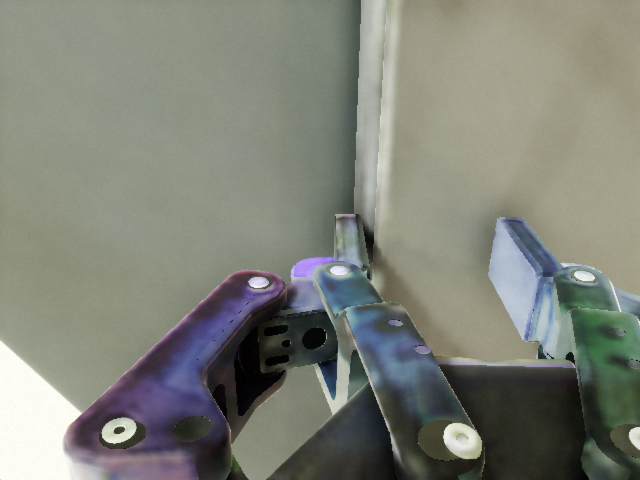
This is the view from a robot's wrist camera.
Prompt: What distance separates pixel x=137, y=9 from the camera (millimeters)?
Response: 133

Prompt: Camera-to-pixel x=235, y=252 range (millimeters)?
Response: 168

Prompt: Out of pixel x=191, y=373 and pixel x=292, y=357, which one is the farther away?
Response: pixel x=292, y=357

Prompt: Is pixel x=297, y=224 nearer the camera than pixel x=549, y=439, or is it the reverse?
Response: pixel x=549, y=439

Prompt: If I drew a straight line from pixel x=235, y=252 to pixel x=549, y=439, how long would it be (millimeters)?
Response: 110

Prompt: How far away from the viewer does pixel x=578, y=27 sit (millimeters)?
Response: 151

